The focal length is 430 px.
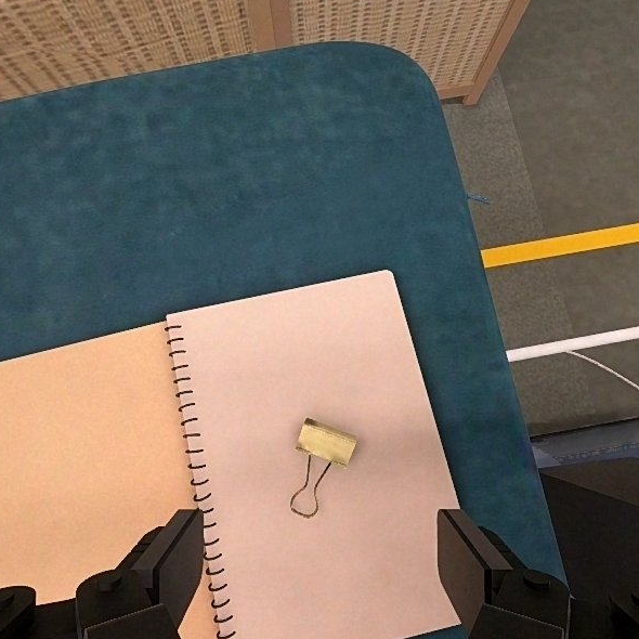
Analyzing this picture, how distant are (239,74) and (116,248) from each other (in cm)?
15.5

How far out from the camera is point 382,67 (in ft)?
1.037

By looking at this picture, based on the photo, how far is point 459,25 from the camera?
2.874 feet

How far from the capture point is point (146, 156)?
304mm

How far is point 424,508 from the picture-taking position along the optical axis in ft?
0.834

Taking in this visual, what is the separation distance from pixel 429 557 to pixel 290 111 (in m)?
0.304

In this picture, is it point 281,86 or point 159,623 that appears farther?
point 281,86

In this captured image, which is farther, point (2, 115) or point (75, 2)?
point (75, 2)

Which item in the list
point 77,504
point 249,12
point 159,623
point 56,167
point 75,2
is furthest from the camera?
point 249,12

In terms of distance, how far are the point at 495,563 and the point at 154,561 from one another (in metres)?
0.079

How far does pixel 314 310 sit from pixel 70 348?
158mm

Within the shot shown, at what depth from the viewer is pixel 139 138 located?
307 millimetres

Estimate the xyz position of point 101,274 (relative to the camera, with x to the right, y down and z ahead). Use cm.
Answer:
(-14.6, -3.0, 28.9)

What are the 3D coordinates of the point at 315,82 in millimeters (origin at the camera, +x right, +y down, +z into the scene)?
(-3, -171, 314)

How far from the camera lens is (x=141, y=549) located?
0.114 m

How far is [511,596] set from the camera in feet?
0.282

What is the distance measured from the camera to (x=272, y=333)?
0.273 metres

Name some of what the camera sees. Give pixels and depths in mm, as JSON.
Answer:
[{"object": "gold binder clip", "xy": [333, 451], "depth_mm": 256}]
